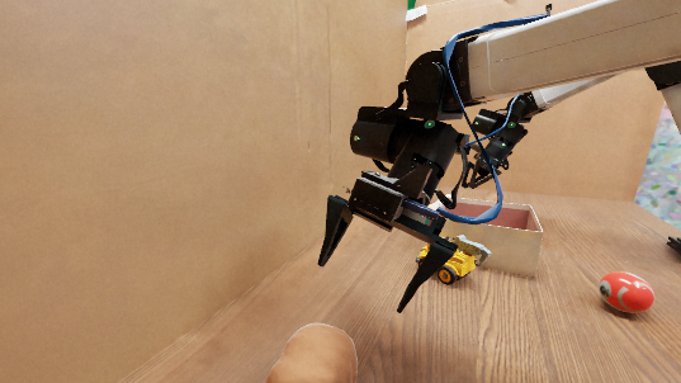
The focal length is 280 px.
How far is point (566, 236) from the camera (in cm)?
70.3
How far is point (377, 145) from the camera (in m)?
0.351
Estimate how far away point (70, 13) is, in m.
0.261
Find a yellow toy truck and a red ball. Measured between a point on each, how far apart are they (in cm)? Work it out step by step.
Yellow toy truck: at (463, 268), depth ≈ 48.5 cm
Red ball: at (622, 284), depth ≈ 41.4 cm
Gap in the image plane ≈ 20.1 cm
Depth gap = 48.5 - 41.4 = 7.1 cm
Straight-line distance = √(gap in the image plane² + depth gap²) = √(20.1² + 7.1²) = 21.3 cm
